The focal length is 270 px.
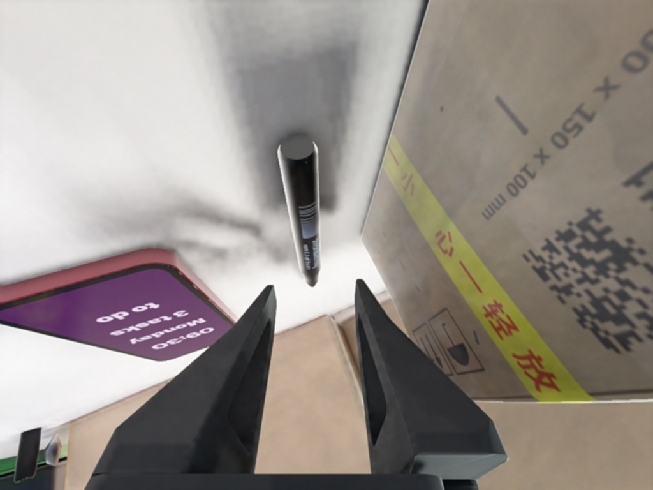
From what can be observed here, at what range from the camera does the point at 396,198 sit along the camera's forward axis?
118 millimetres

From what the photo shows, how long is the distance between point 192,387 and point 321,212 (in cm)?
9.8

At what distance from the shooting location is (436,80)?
7.8 centimetres

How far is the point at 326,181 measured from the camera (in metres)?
0.13

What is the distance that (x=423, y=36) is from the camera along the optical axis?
0.08 meters

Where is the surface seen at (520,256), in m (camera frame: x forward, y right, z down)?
(0.067, 0.048, 0.003)

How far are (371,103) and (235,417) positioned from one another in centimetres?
12.8

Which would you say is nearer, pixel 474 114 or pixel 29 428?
pixel 474 114

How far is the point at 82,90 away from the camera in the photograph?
6.7 centimetres

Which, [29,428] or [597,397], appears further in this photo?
[29,428]

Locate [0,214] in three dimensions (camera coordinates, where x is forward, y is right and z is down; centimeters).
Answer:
(8.6, -10.3, -1.0)

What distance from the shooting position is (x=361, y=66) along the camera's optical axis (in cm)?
8.6

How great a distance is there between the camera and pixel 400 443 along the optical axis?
0.06 meters

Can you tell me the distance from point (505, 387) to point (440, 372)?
0.03 meters

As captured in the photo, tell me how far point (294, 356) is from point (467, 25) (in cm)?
31.2

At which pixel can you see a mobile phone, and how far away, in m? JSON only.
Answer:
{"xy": [125, 295], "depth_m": 0.131}

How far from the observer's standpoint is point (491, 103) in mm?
64

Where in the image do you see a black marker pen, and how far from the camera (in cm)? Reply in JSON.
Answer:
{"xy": [306, 184], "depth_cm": 10.1}

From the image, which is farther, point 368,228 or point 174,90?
point 368,228
